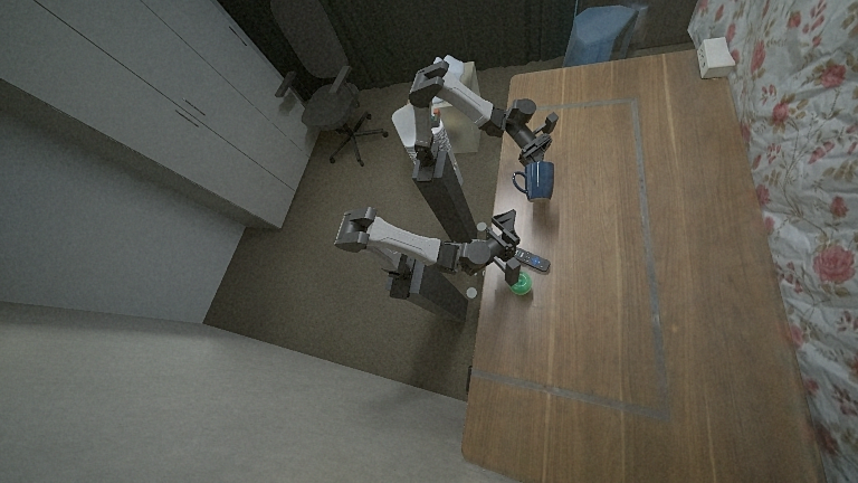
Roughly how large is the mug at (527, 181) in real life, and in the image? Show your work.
Actual size ≈ 11.3 cm
Edge pixels: (513, 181), (553, 181)
Apparent size = 553 − 513 = 40 px
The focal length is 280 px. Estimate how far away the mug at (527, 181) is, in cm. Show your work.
Distance = focal length × actual size ÷ apparent size = 280 × 11.3 ÷ 40 = 79.1 cm
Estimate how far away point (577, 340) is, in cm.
79.6
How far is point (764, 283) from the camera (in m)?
0.71
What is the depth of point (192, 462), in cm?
50.1
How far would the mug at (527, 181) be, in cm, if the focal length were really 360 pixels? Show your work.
Distance = focal length × actual size ÷ apparent size = 360 × 11.3 ÷ 40 = 101.7 cm
